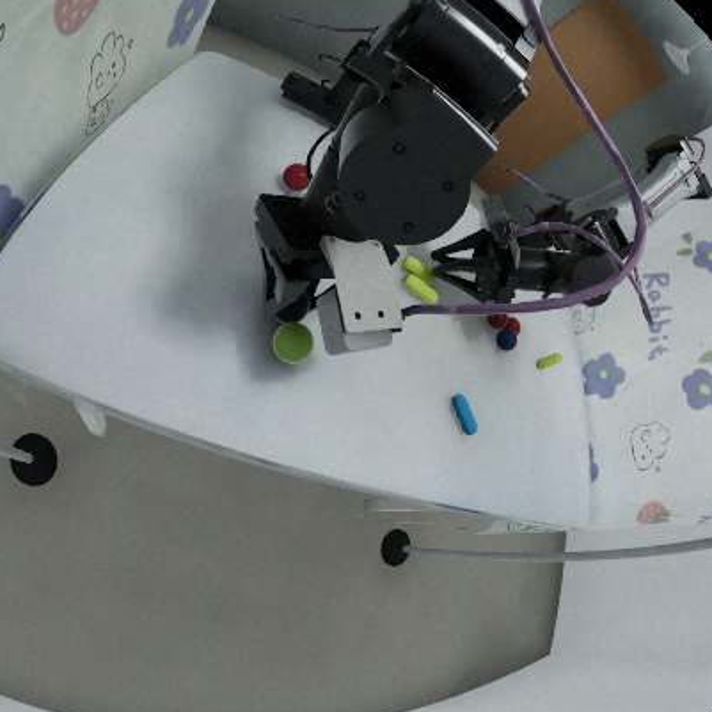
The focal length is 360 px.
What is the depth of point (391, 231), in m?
0.150
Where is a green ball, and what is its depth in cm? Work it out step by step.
Pixel: (288, 336)
Edges: (293, 321), (293, 363)
Size in pixels = 363 − 321 = 42 px
Actual size ≈ 3.5 cm
Distance from the camera = focal length × actual size / size in pixels = 360 × 3.5 / 42 = 30.0 cm
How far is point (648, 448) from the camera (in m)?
0.491
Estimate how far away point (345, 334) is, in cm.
21.9
